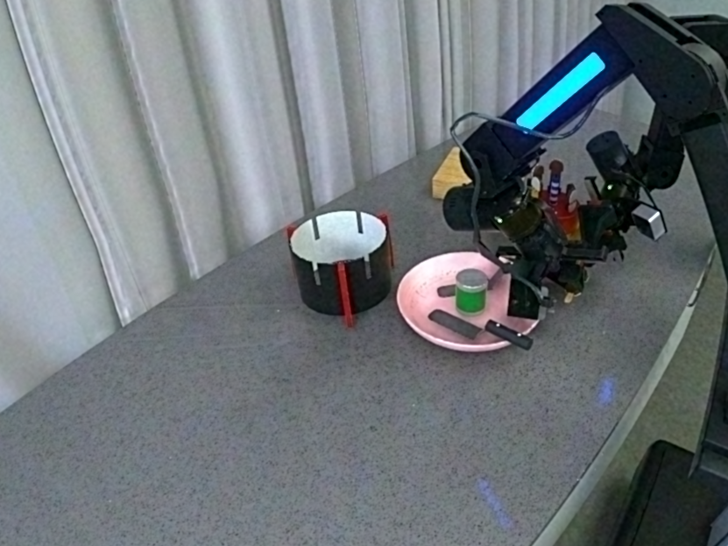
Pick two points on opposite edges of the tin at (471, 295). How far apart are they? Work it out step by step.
True size ≈ 7.4 cm
Edges: (471, 268), (471, 317)
Apparent size = 317 - 268 = 49 px
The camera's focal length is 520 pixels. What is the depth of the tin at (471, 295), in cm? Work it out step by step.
Distance from the camera = focal length · true size / apparent size = 520 · 7.4 / 49 = 78.5 cm
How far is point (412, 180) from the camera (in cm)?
113.8
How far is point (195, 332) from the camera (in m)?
0.833
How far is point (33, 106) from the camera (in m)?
0.603
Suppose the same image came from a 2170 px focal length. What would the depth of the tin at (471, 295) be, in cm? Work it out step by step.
Distance from the camera = focal length · true size / apparent size = 2170 · 7.4 / 49 = 327.7 cm
